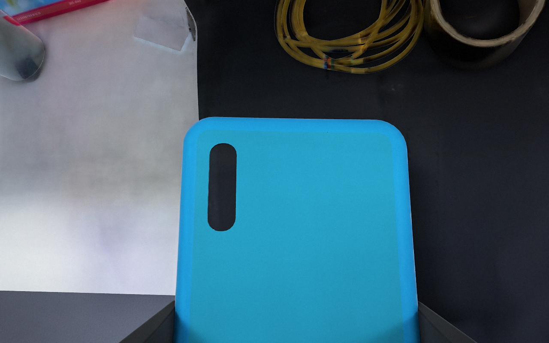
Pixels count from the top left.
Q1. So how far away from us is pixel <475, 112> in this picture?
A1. About 14.1 cm.

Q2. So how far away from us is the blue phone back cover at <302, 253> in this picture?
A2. About 9.6 cm.

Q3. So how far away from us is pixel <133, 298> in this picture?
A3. About 114.5 cm.

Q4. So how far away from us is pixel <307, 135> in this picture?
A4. About 10.4 cm.

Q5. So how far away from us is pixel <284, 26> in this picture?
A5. About 17.1 cm.

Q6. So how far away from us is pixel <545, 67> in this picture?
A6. About 13.8 cm.

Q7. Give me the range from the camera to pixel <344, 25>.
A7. About 16.6 cm.

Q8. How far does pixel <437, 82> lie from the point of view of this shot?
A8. About 14.8 cm.

